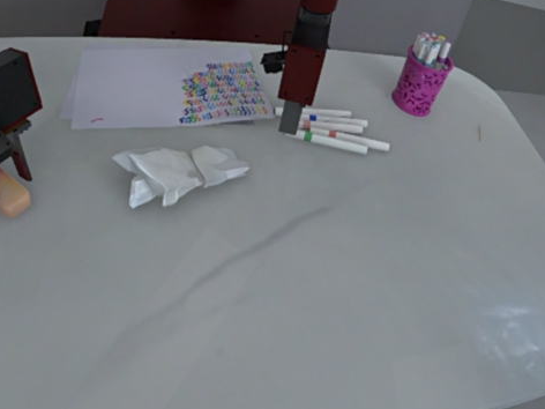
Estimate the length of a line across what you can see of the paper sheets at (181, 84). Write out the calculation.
Physical size: about 31.0 cm
Endpoints: (70, 86), (260, 83)
Size in the image = sqrt((260 - 70)^2 + (86 - 83)^2) = 190 px
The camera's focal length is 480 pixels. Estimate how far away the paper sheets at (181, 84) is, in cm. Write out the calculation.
Distance from the camera = focal length * physical size / size in the image = 480 * 31.0 / 190 = 78.3 cm
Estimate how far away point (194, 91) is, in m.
0.75
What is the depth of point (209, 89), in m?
0.76
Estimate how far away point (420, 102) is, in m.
0.78
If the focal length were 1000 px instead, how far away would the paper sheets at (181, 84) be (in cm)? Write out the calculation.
Distance from the camera = focal length * physical size / size in the image = 1000 * 31.0 / 190 = 163.2 cm
